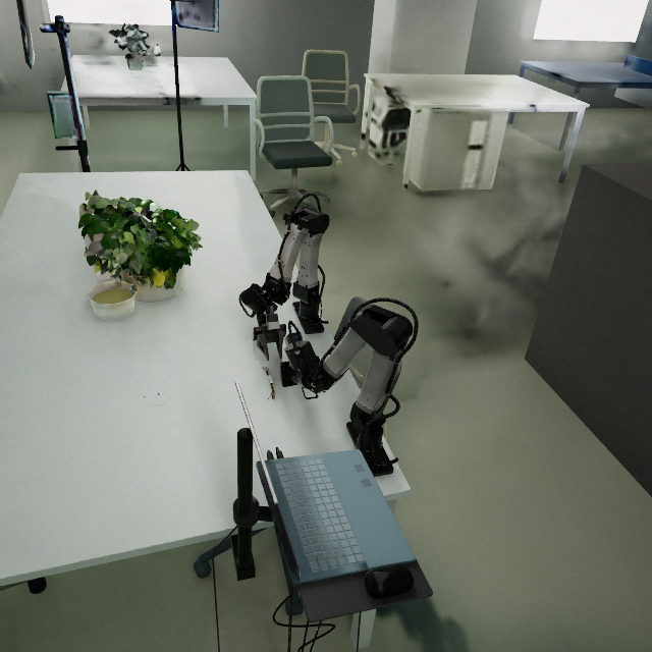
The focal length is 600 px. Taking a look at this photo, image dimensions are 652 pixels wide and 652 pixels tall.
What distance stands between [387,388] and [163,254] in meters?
0.965

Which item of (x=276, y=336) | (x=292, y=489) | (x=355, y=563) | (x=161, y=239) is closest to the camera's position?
(x=355, y=563)

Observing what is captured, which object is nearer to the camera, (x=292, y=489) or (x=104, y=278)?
(x=292, y=489)

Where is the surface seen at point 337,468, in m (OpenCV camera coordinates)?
(0.026, 0.320, 1.349)

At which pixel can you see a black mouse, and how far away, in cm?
(394,579), 109.5 cm

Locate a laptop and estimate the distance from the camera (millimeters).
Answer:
(332, 537), 1182 millimeters

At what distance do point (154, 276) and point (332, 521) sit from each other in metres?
1.131

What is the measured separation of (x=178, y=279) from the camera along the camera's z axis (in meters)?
2.170

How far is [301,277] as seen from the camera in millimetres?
2003

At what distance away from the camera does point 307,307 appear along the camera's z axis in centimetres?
206.7

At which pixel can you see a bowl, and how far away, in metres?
(118, 309), 2.027 metres

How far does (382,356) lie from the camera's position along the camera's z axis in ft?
4.567

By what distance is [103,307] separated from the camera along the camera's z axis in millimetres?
2008

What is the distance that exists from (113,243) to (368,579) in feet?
4.497

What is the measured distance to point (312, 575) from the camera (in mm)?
1102

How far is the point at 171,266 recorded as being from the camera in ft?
6.631

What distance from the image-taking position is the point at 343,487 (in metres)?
1.302

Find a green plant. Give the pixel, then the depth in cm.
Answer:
[166,246], 201.3 cm

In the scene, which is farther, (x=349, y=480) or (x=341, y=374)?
(x=341, y=374)

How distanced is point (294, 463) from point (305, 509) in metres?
0.134

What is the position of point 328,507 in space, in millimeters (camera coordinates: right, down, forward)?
(5, 378, 1245)
